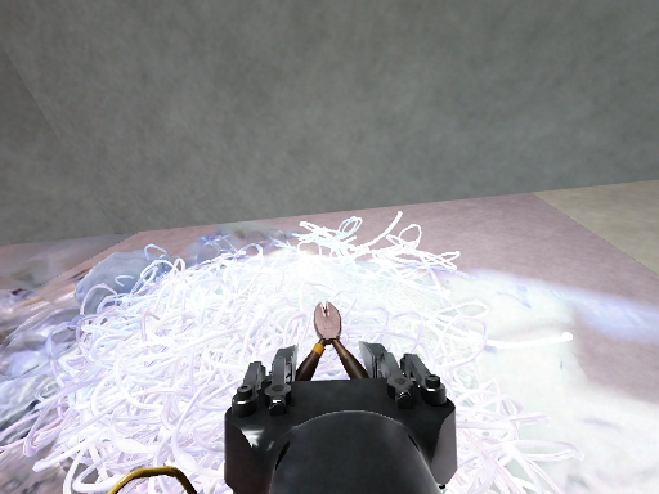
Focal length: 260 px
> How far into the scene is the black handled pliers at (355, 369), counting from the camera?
Approximately 19.0 cm
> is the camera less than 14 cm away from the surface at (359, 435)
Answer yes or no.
Yes
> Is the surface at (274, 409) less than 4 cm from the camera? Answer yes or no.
No
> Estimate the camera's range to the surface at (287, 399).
Approximately 10.8 cm
